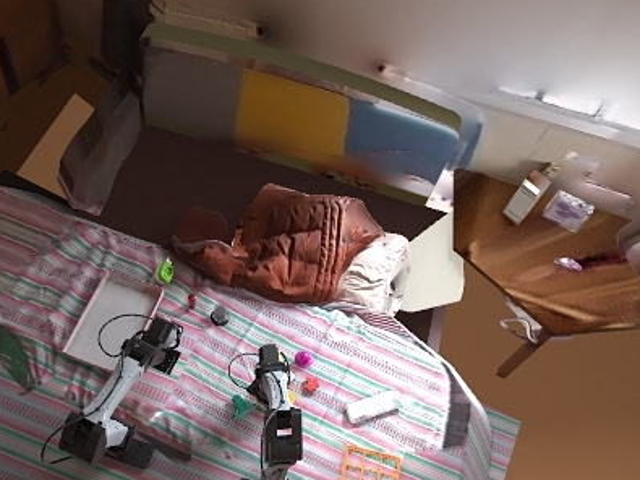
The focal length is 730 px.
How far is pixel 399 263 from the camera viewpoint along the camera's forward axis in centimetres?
250.1

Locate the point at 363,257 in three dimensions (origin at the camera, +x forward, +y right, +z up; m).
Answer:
(2.470, 0.149, -0.058)

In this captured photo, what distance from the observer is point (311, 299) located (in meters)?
2.390

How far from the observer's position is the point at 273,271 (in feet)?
7.744

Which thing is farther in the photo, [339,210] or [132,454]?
[339,210]

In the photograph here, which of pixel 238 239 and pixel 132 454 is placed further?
pixel 238 239

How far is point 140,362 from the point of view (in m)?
1.803

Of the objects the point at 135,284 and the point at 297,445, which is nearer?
the point at 297,445

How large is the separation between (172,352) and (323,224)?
676mm

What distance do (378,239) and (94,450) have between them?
1180mm

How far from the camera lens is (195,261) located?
7.687 ft

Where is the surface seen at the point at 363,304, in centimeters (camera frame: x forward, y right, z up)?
(241.8, 14.6, -21.3)

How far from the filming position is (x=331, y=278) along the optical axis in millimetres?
2392

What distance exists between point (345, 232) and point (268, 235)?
265mm

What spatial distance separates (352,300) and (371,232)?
9.56 inches

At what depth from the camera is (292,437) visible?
5.793 ft

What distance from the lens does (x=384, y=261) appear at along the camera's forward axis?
248.1 centimetres
